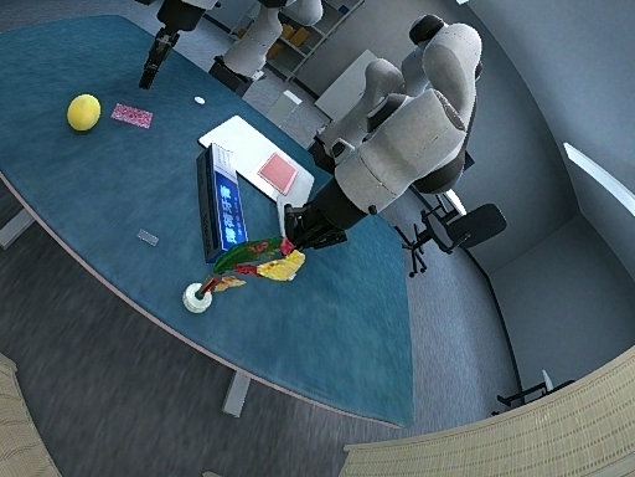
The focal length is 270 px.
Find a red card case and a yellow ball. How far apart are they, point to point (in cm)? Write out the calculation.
Red card case: pixel (282, 169), depth ≈ 66.3 cm
Yellow ball: pixel (86, 118), depth ≈ 30.0 cm
Difference in the image plane ≈ 28.6 cm
Depth difference = 66.3 − 30.0 = 36.3 cm
Straight-line distance = √(difference in the image plane² + depth difference²) = √(28.6² + 36.3²) = 46.2 cm
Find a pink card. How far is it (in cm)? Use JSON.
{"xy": [127, 113], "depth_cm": 41.6}
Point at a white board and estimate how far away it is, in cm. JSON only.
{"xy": [246, 145], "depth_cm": 62.9}
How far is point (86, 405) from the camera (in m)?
0.538
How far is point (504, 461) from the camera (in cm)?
49.8
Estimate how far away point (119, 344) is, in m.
0.744
